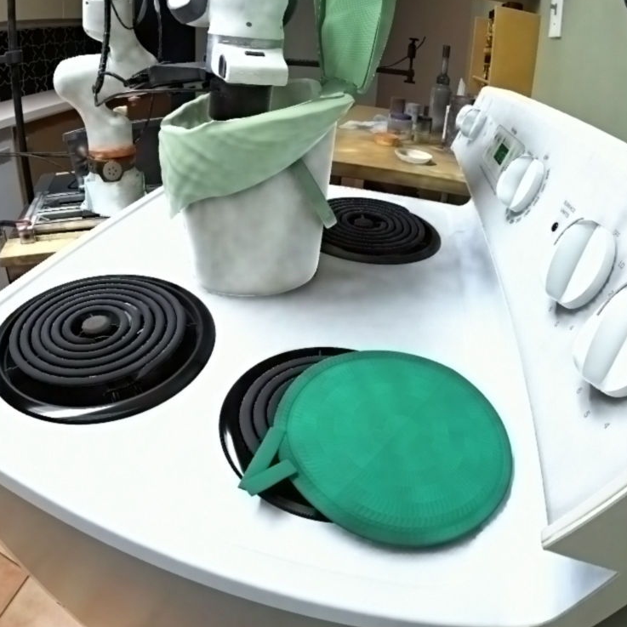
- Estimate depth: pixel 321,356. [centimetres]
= 40.9
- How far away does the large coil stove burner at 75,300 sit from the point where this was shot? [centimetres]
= 44.6
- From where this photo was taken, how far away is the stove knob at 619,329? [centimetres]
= 15.6
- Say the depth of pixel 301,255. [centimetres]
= 50.2
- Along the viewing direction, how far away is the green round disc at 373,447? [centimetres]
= 31.6
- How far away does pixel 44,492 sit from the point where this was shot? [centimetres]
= 25.8
